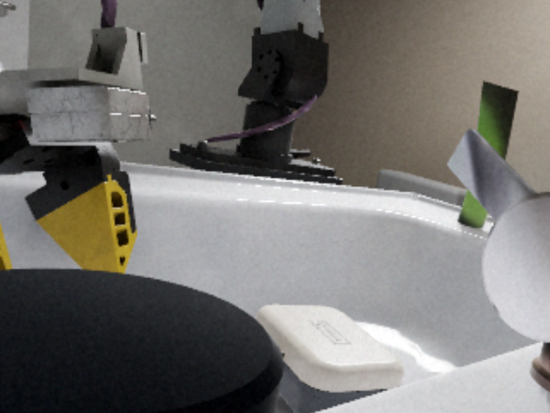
Of the spot at x=532, y=398 and the spot at x=341, y=333, the one sitting further away is the spot at x=341, y=333.
In this photo, of the spot at x=489, y=184 and the spot at x=259, y=0, the one closer to the camera is the spot at x=489, y=184.
Ranking the spot at x=290, y=59 and the spot at x=105, y=117 by depth, the farther comes out as the spot at x=290, y=59.
The estimated depth of the spot at x=261, y=76 from the camera is 69.2 centimeters.
The distance from the spot at x=489, y=184 to the spot at x=290, y=59 is 51.0 centimeters.
The spot at x=259, y=0 and the spot at x=261, y=76 are 9.9 centimeters apart.
